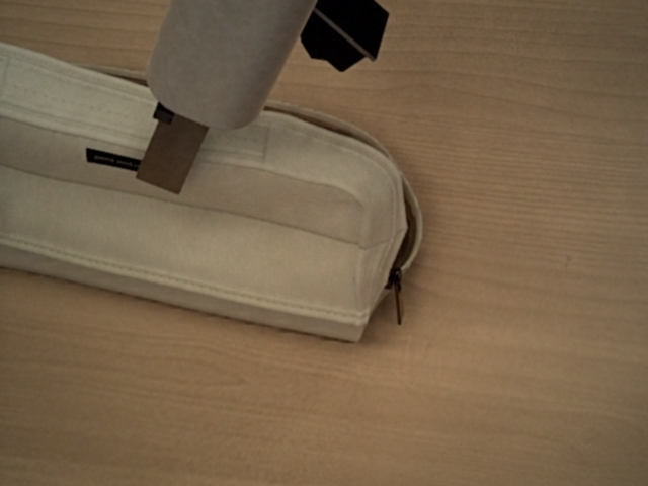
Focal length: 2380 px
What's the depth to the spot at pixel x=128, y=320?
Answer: 1.065 meters
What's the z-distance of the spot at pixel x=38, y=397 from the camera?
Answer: 1.044 meters
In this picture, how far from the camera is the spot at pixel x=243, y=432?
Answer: 1.041 meters
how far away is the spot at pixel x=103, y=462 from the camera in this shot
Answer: 1.031 meters
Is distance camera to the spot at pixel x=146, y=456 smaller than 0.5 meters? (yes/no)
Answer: No
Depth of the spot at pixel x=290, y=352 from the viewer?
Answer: 1.061 meters
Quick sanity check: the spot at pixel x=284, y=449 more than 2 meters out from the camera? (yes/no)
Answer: No
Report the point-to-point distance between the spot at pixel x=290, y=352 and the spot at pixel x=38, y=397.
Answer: 0.113 meters
